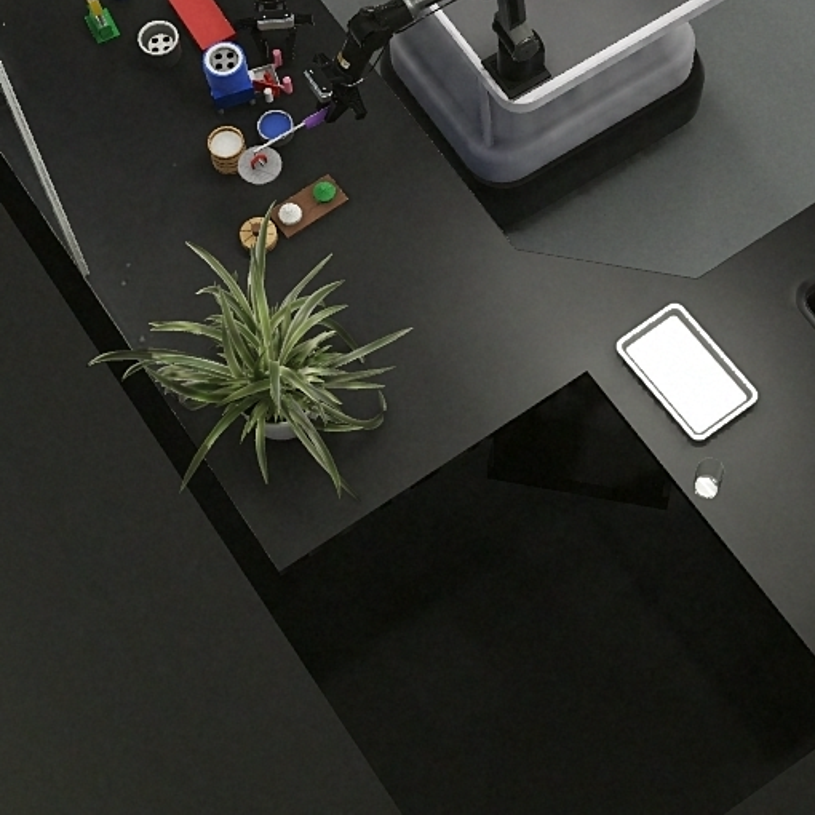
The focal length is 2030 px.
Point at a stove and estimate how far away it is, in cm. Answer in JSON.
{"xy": [226, 93], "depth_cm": 416.8}
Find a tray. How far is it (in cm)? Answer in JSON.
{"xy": [700, 409], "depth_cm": 392.6}
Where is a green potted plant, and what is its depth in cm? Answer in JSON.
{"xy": [259, 350], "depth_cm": 377.1}
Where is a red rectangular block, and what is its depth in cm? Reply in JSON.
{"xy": [210, 23], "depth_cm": 429.4}
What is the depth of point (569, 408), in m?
4.242
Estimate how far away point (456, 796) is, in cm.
438.6
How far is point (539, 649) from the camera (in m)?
4.528
